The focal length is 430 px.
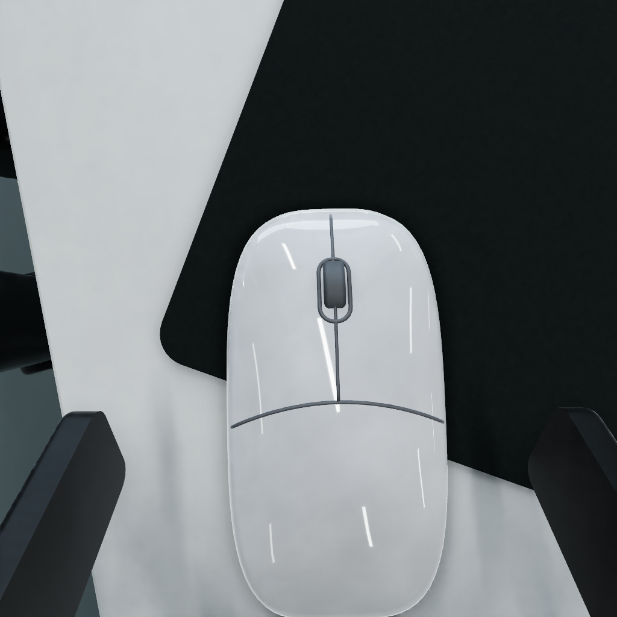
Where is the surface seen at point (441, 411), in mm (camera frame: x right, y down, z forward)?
(34, 27, 113)

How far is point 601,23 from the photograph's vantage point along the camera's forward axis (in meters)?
0.136

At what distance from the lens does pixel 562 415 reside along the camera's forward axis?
79 millimetres

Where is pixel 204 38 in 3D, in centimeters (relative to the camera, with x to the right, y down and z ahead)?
(-3.3, -8.6, 13.8)

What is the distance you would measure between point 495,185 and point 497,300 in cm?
3.5

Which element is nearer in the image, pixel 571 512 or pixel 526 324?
pixel 571 512

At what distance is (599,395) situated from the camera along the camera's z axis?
0.129 metres

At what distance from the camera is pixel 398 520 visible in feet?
0.354

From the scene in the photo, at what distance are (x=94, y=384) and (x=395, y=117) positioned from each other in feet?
0.403

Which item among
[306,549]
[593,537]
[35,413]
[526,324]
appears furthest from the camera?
[35,413]

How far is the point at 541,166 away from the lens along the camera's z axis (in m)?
0.133

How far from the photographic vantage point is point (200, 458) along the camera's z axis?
0.427 ft

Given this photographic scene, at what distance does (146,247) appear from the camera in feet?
0.440

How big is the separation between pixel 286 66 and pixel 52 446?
12.2cm

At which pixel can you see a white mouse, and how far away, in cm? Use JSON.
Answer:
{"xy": [335, 485], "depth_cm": 10.6}

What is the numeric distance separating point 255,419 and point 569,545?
69 millimetres

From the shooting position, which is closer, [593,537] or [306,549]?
[593,537]

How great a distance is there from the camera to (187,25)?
0.139 m
